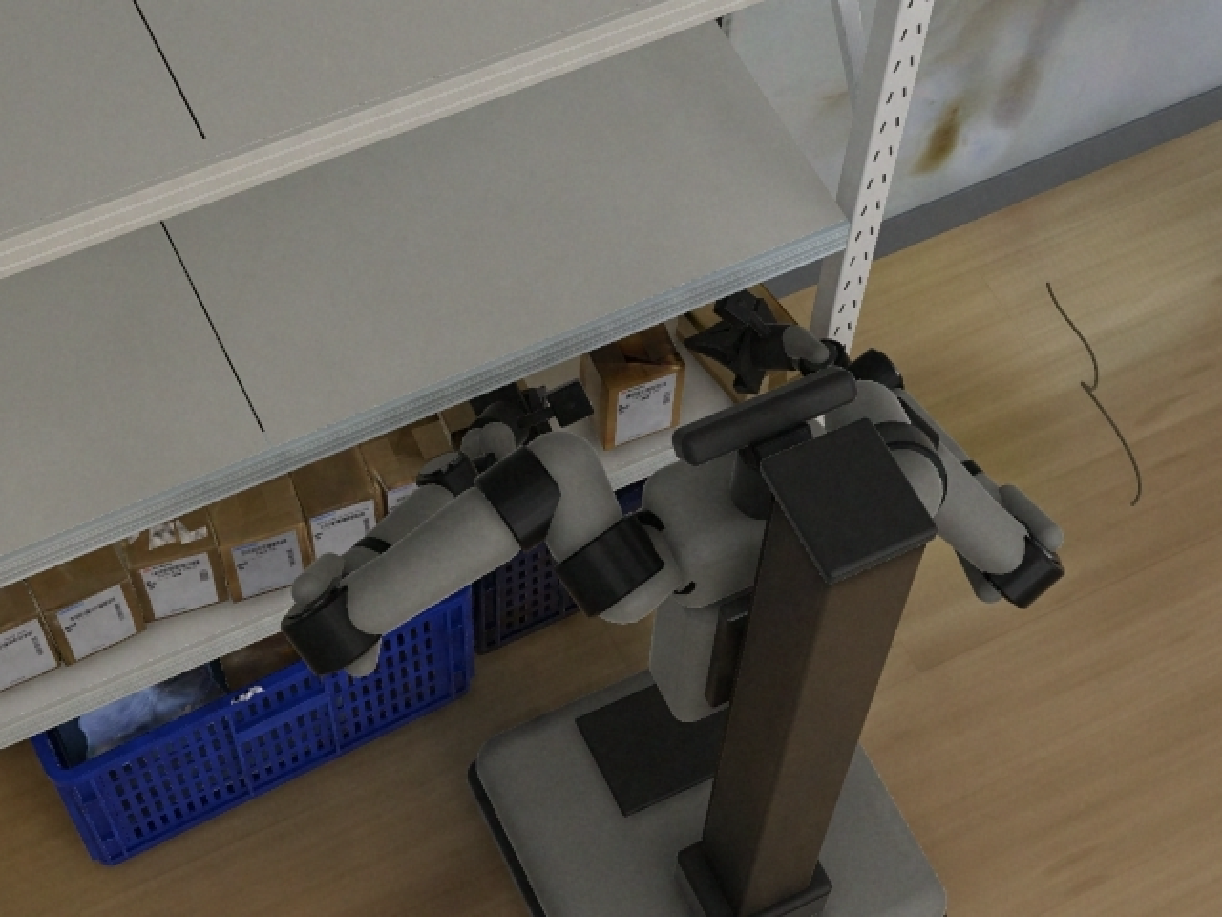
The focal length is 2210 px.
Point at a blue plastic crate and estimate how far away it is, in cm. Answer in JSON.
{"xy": [445, 656], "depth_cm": 299.4}
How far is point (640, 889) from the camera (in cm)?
278.9
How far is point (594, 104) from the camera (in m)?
2.574
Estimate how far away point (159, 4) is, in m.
1.974
